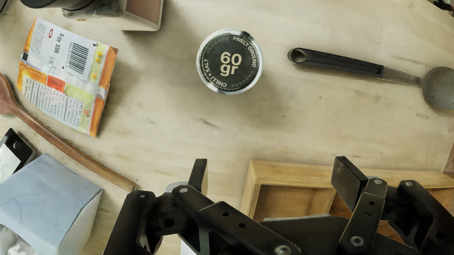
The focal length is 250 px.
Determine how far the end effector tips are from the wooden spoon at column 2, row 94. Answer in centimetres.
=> 39.3 centimeters
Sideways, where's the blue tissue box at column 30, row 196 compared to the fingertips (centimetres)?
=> 26.0 centimeters to the left
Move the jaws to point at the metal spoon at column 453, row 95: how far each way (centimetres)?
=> 31.8 centimeters to the right, 3.7 centimeters up
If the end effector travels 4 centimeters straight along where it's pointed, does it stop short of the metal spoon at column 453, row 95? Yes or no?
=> Yes
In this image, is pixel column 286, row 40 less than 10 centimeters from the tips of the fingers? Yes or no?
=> No
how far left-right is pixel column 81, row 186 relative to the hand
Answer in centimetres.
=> 22.6 centimeters to the left
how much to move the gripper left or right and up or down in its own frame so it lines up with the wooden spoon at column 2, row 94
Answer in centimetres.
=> 37.4 centimeters to the left, 3.9 centimeters up
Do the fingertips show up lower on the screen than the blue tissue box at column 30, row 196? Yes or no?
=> No
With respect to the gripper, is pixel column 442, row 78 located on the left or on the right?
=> Right
